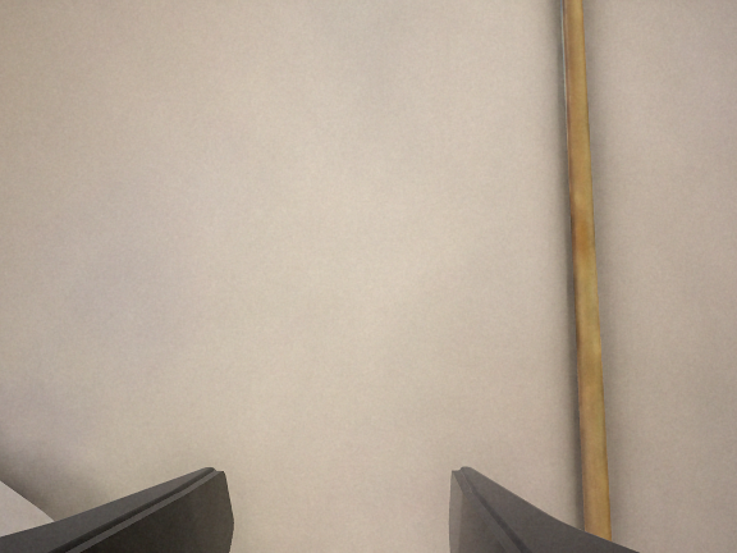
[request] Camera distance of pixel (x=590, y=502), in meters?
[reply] I'd say 0.160 m.
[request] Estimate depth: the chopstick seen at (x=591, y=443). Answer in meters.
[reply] The camera is 0.162 m from the chopstick seen at (x=591, y=443).
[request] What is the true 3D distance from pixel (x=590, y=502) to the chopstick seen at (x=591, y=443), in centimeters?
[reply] I'd say 1.1 cm.
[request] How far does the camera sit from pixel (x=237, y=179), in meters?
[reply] I'd say 0.173 m.
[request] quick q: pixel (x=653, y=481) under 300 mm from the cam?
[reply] yep
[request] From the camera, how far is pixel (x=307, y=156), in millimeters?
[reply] Estimated at 175 mm.
